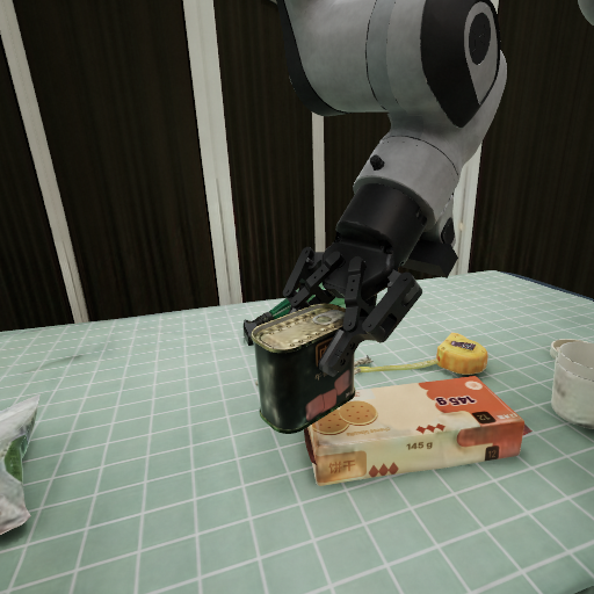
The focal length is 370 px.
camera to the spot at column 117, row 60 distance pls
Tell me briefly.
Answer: 90.7 centimetres or so.
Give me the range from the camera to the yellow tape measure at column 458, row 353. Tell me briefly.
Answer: Looks like 53.7 centimetres.
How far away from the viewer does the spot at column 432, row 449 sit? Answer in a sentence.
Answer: The camera is 37.2 centimetres from the spot at column 432, row 449.
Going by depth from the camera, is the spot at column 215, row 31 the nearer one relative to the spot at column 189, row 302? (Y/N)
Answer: Y
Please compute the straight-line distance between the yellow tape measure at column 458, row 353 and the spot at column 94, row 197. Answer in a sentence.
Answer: The distance is about 101.8 centimetres.
